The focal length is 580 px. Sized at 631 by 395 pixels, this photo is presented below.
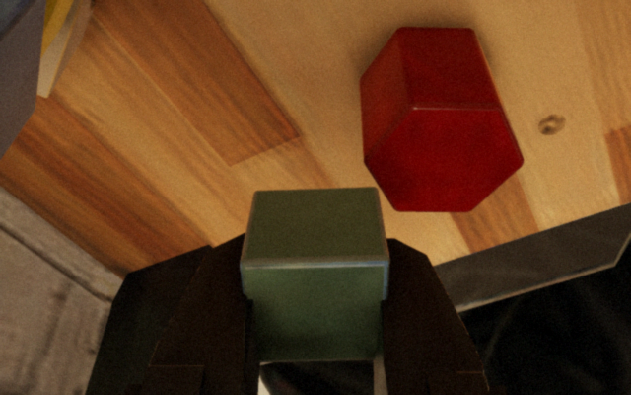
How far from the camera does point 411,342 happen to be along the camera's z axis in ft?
0.35

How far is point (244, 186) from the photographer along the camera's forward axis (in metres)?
0.21

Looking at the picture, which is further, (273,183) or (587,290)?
(587,290)

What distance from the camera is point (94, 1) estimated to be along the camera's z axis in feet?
0.53

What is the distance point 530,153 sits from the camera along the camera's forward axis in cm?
20.1

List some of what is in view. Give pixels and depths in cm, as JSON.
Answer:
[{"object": "red block", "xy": [443, 141], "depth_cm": 14.5}, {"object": "green block", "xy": [322, 309], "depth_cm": 11.8}]

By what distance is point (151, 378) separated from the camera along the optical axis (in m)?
0.10

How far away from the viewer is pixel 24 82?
0.10 m

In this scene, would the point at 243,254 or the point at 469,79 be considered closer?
the point at 243,254

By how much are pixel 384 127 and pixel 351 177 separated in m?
0.06

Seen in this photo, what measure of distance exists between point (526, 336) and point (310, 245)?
0.893 ft

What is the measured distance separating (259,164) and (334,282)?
0.319 feet

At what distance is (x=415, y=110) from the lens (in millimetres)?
138

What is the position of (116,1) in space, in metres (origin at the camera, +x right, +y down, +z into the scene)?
(-0.055, -0.055, 0.160)

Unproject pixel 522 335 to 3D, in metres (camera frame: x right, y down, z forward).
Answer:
(0.125, 0.083, 0.347)

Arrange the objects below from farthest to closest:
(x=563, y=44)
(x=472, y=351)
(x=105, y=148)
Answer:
(x=105, y=148)
(x=563, y=44)
(x=472, y=351)

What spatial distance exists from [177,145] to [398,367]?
123 millimetres

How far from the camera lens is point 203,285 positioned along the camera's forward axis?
4.66 inches
